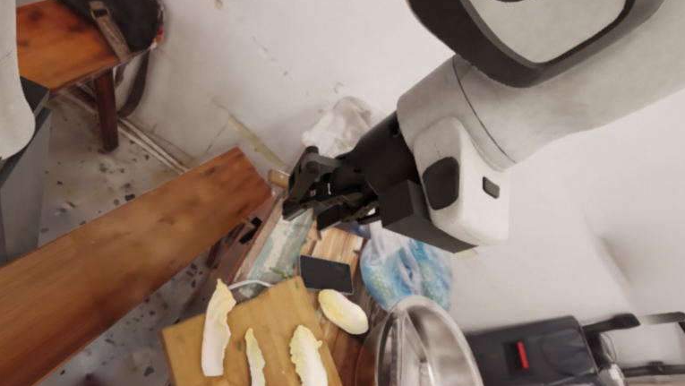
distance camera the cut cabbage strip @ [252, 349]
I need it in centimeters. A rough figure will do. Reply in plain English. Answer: The estimated depth of the cut cabbage strip @ [252, 349] from the camera is 44cm.
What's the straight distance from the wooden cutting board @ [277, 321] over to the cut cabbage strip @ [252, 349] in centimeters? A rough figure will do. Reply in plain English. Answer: From the wooden cutting board @ [277, 321] to the cut cabbage strip @ [252, 349] it is 6cm.
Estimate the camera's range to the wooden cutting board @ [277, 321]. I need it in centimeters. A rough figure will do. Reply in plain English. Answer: The camera sees the wooden cutting board @ [277, 321] at a depth of 49cm.
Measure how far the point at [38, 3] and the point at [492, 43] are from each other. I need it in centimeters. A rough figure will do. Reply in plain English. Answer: The direct distance between the point at [38, 3] and the point at [492, 43] works out to 107cm.
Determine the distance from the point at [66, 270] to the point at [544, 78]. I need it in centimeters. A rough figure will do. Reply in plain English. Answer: The direct distance between the point at [66, 270] and the point at [544, 78] works out to 77cm.
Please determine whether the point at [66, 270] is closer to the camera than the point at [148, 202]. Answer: Yes.
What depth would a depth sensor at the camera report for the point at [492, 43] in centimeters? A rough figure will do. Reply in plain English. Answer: The camera sees the point at [492, 43] at a depth of 15cm.
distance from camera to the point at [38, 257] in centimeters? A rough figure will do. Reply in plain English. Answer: The point at [38, 257] lies at roughly 52cm from the camera.
